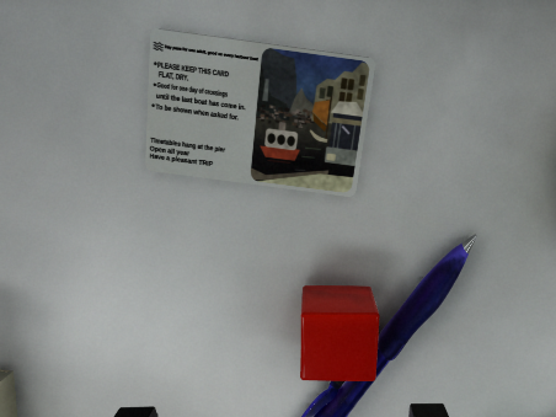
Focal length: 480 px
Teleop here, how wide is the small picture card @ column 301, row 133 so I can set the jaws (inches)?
Something like 2.1 in.
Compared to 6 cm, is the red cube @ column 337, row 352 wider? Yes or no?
no
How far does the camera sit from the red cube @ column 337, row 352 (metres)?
0.182 m, roughly.
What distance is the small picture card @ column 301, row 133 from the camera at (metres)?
It's 0.189 m away.
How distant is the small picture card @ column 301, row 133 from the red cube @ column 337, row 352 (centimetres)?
About 8.6 cm.
